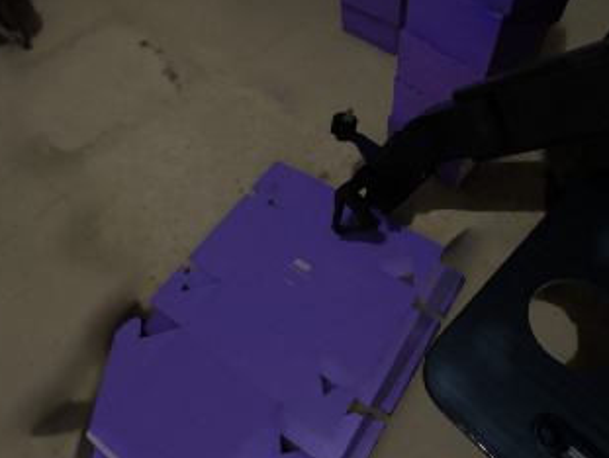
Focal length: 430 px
The surface at (x=347, y=296) has a depth from the camera of 57.2 centimetres.
The photo places the cardboard box blank at (x=220, y=425) at a depth of 51.2 centimetres.
The vector from the surface at (x=100, y=49) to the cardboard box blank at (x=220, y=425) has a length of 81.0 centimetres.
The depth gap between the surface at (x=484, y=200) and the farther surface at (x=73, y=47) is 29.7 centimetres.
